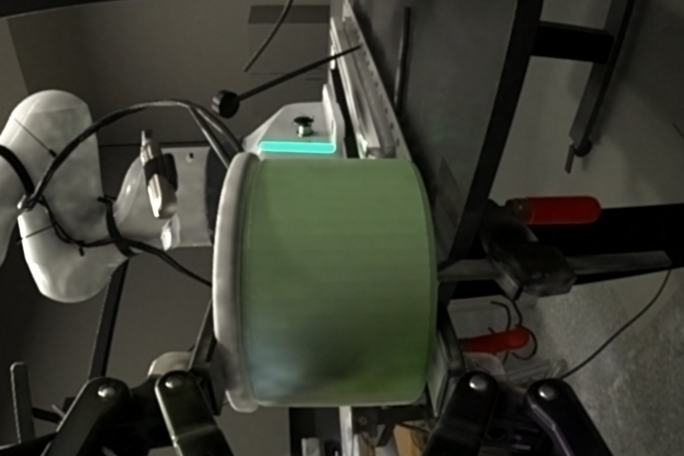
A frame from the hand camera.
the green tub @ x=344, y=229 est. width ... 5.9 cm
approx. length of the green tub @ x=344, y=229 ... 8.8 cm
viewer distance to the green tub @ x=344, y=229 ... 14.1 cm
